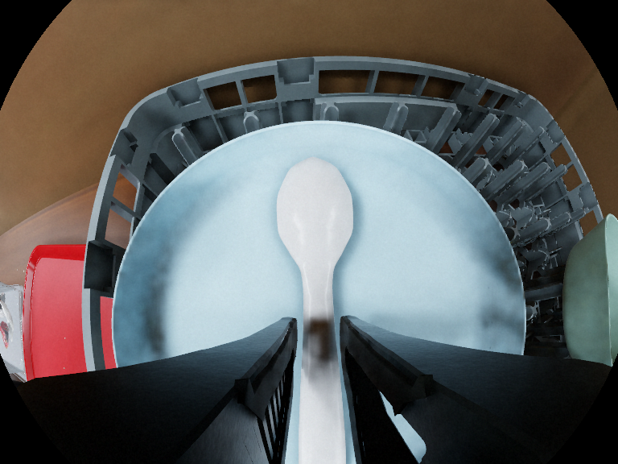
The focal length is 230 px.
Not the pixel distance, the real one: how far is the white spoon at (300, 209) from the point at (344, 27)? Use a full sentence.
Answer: A straight line from the white spoon at (300, 209) to the point at (344, 27) would be 16.5 centimeters long.
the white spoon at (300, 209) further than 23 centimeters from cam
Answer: Nope
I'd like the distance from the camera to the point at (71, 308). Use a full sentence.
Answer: The point at (71, 308) lies at roughly 16.7 centimeters from the camera.
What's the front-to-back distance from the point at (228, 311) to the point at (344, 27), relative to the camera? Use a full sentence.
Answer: Seen from the camera, the point at (344, 27) lies further off than the point at (228, 311) by about 4.2 centimeters.
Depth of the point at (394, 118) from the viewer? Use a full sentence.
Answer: In camera coordinates, the point at (394, 118) has a depth of 14.3 centimeters.
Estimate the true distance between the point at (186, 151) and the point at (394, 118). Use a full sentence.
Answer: Going straight from the point at (186, 151) to the point at (394, 118) covers 15.4 centimeters.
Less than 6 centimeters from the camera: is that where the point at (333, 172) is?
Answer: Nope
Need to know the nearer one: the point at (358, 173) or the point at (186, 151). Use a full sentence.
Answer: Comparing the point at (358, 173) with the point at (186, 151), the nearer to the camera is the point at (358, 173).
